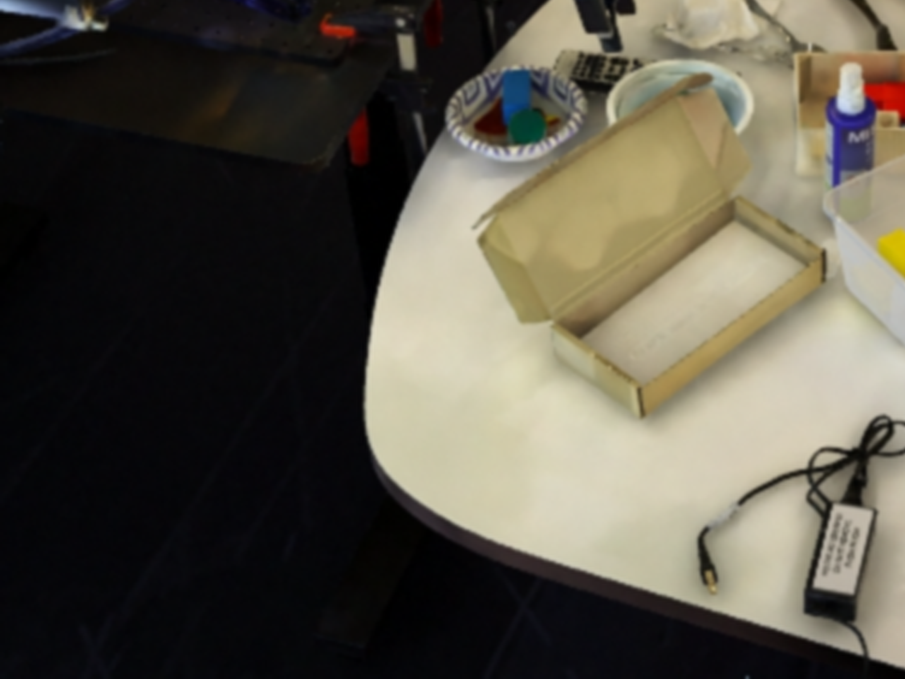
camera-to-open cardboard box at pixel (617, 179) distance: 8 feet
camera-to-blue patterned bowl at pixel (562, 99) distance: 8 feet
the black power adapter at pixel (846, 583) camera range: 7 feet
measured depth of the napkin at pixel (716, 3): 9 feet
